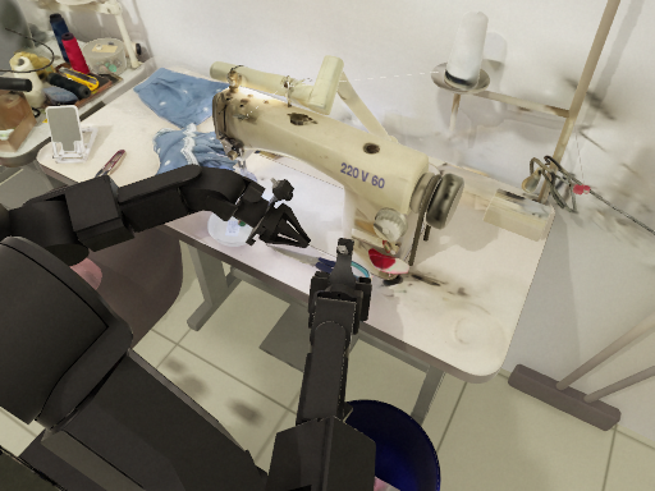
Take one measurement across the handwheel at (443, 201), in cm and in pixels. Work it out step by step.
Actual size ≈ 9.6 cm
Edge pixels: (433, 227), (454, 173)
Apparent size = √((454 - 433)² + (227 - 173)²) = 58 px
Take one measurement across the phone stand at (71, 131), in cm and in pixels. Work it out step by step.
Actual size ≈ 13.0 cm
Edge pixels: (70, 104), (74, 163)
Apparent size = √((74 - 70)² + (163 - 104)²) = 59 px
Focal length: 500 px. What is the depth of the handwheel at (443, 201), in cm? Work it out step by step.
Depth = focal length · actual size / apparent size = 500 · 9.6 / 58 = 82.8 cm
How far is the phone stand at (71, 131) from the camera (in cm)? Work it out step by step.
Depth = focal length · actual size / apparent size = 500 · 13.0 / 59 = 110.2 cm
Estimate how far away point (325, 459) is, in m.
0.529
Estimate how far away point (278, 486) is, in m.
0.551
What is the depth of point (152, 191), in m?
0.858
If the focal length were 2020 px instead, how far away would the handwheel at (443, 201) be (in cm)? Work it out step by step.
Depth = focal length · actual size / apparent size = 2020 · 9.6 / 58 = 334.3 cm
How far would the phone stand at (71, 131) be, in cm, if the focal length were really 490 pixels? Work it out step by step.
Depth = focal length · actual size / apparent size = 490 · 13.0 / 59 = 108.0 cm
